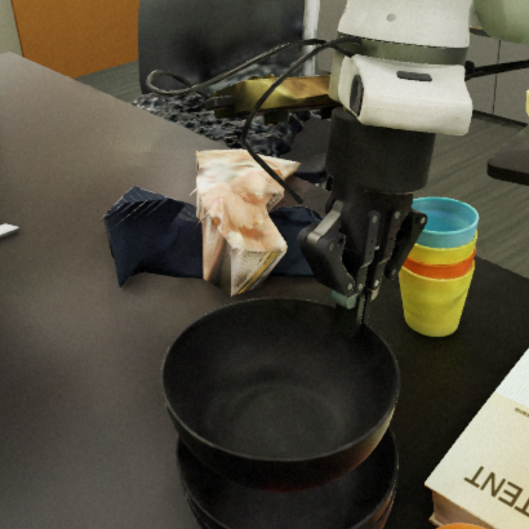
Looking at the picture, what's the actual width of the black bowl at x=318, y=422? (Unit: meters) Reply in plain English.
Somewhere near 0.168 m.
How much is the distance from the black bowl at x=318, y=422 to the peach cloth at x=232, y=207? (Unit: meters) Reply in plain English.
Just about 0.388 m.
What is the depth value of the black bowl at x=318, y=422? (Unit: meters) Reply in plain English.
I'd say 0.516 m.
